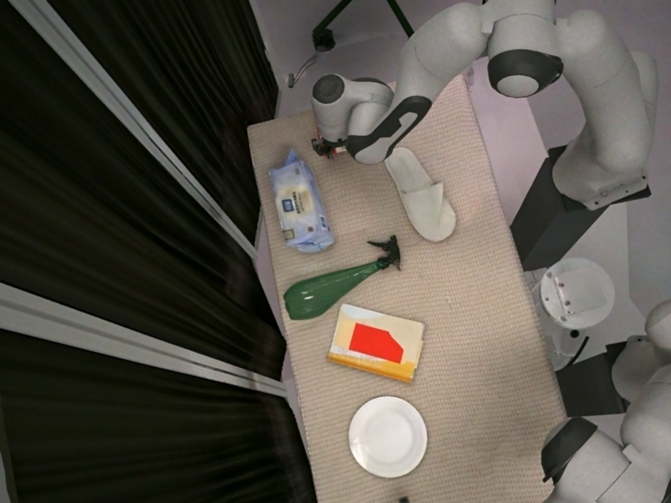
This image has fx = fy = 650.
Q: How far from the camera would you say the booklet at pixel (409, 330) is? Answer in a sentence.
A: I'd say 1.56 m.
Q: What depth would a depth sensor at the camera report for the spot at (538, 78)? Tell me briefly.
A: Approximately 1.06 m.
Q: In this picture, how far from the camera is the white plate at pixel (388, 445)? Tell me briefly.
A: 1.50 m or so.
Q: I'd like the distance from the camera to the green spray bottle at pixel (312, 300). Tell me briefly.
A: Approximately 1.52 m.
